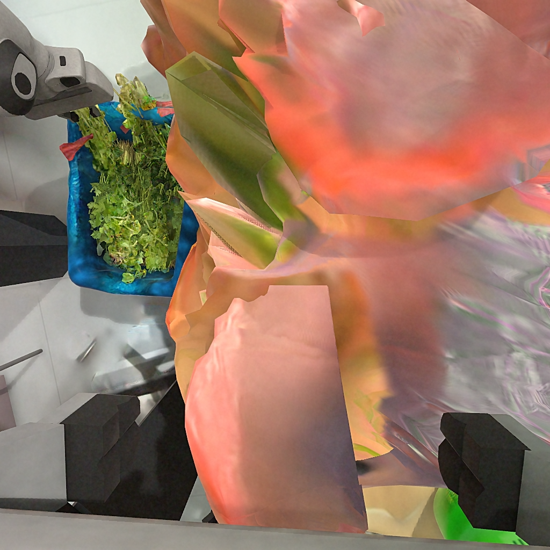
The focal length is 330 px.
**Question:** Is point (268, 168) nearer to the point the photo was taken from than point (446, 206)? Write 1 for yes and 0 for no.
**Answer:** 0

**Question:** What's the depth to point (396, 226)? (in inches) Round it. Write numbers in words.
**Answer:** six inches

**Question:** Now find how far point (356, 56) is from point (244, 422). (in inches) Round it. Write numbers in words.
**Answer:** five inches

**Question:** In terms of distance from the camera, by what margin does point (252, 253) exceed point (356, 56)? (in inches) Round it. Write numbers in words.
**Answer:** two inches

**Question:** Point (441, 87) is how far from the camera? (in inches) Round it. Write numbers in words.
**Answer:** five inches

